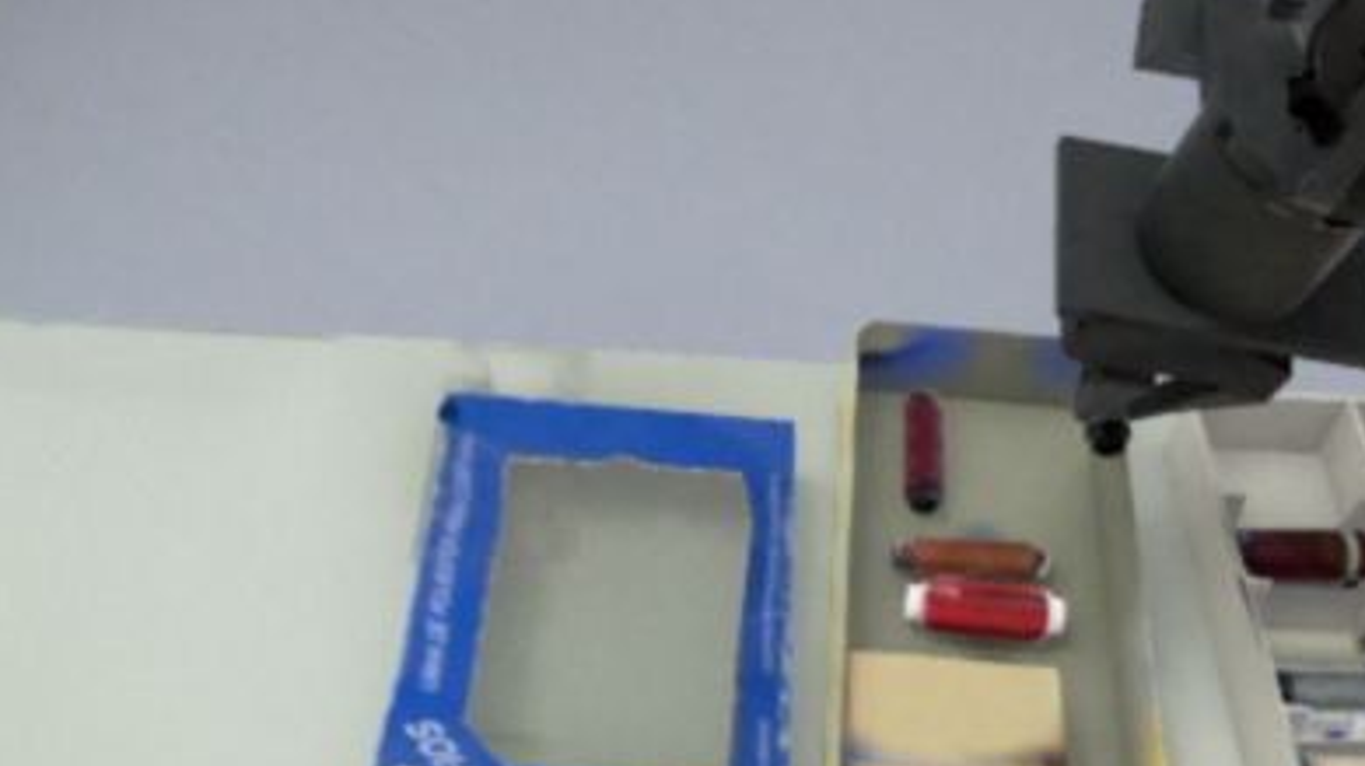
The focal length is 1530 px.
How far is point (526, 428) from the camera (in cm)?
60.8
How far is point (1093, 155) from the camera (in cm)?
47.9
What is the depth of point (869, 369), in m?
0.661
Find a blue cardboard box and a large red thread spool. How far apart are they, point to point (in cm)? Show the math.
Blue cardboard box: pixel (663, 536), depth: about 57.4 cm
Large red thread spool: pixel (971, 610), depth: about 57.6 cm
Offset in the image plane: about 11.9 cm
Depth offset = 57.6 - 57.4 = 0.2 cm
Total distance = sqrt(offset in the image plane^2 + depth offset^2) = sqrt(11.9^2 + 0.2^2) = 11.9 cm
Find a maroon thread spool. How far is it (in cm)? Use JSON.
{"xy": [925, 494], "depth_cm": 61.8}
